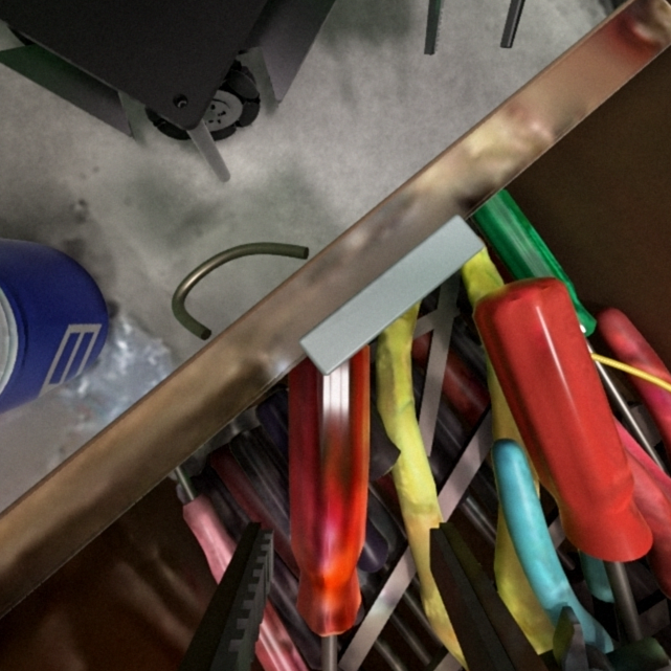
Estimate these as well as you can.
1. Estimate the camera's range to the red screwdriver at [329, 511]. Roughly is fine.
0.10 m.
2. Find the distance between the surface at [256, 561] and the camera. Roughly is fine.
0.08 m.
3. For the log: distance between the red screwdriver at [329, 511] and the surface at [245, 14]? Roughly is fine.
0.39 m.
4. Work out how far the surface at [16, 144] is from the camera's viewpoint. Roughly is fine.
0.54 m.
5. Is the surface at [300, 444] in front of the surface at [272, 607], as seen from the camera?
Yes.
6. Estimate how far from the lens the surface at [245, 14] is. Roughly is fine.
0.27 m.
7. Quick one: depth of the surface at [588, 72]? Roughly is fine.
0.06 m.
8. Does the surface at [621, 215] fall at a range of less than 0.2 m from the camera?
Yes.
